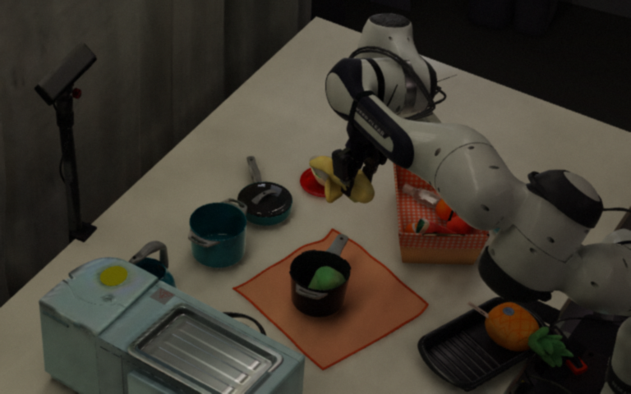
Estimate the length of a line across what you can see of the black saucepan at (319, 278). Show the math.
Physical size ≈ 13.4 cm
Opposite edges: (318, 250), (322, 317)
Size in the image = √((322 - 318)² + (317 - 250)²) = 67 px
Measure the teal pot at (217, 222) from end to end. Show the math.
Physical size ≈ 13.5 cm
Opposite edges: (215, 268), (218, 202)
Size in the image = √((218 - 215)² + (268 - 202)²) = 66 px
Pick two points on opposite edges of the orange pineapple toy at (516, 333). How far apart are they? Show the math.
Physical size ≈ 7.9 cm
Opposite edges: (506, 348), (531, 314)
Size in the image = √((531 - 506)² + (348 - 314)²) = 42 px
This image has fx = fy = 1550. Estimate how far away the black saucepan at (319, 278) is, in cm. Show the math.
Distance = focal length · physical size / size in the image = 1550 · 13.4 / 67 = 310.0 cm
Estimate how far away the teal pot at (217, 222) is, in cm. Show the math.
Distance = focal length · physical size / size in the image = 1550 · 13.5 / 66 = 317.0 cm
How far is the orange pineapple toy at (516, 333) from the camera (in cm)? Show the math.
Distance = focal length · physical size / size in the image = 1550 · 7.9 / 42 = 291.5 cm
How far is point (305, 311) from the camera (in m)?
2.977
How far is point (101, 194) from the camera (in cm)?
336.3
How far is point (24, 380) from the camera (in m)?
2.838
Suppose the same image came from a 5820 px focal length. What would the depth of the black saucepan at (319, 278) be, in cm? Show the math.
Distance = focal length · physical size / size in the image = 5820 · 13.4 / 67 = 1164.0 cm
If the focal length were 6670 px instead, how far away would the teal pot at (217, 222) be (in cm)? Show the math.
Distance = focal length · physical size / size in the image = 6670 · 13.5 / 66 = 1364.3 cm
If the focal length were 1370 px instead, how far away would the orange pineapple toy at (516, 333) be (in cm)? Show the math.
Distance = focal length · physical size / size in the image = 1370 · 7.9 / 42 = 257.7 cm
